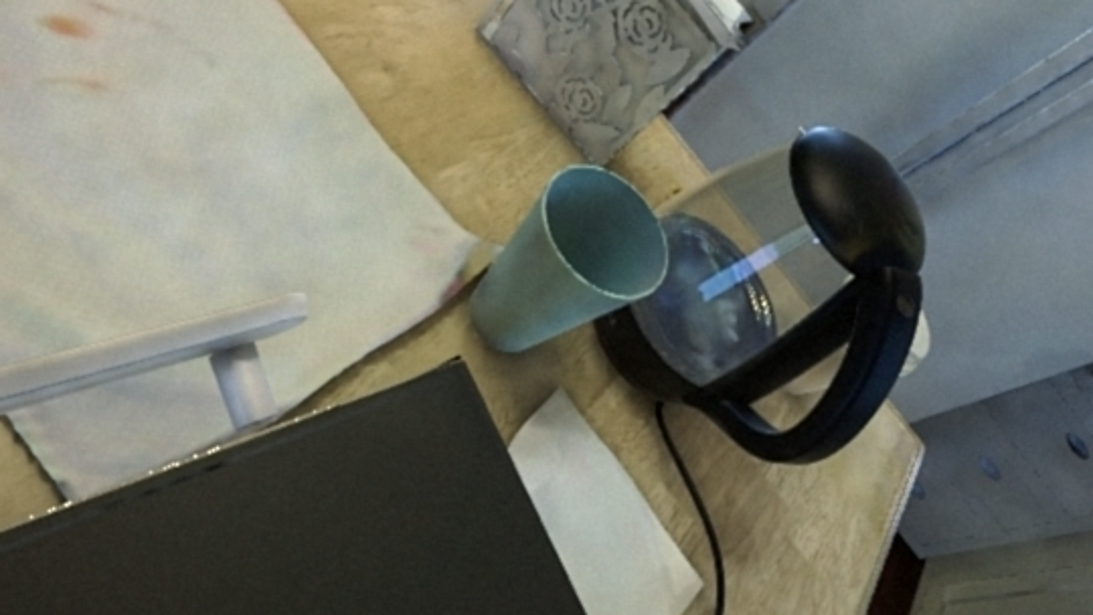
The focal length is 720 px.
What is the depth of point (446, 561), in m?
0.208
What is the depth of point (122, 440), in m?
0.346
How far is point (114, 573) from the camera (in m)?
0.164
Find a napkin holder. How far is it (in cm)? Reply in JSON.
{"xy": [673, 61], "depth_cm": 54.4}
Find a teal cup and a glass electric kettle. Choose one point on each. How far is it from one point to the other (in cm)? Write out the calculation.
Teal cup: at (529, 286), depth ≈ 42.2 cm
Glass electric kettle: at (816, 257), depth ≈ 42.2 cm
Offset across the image ≈ 17.0 cm
Depth offset = 42.2 - 42.2 = 0.0 cm
Distance = √(offset across the image² + depth offset²) = √(17.0² + 0.0²) = 17.0 cm
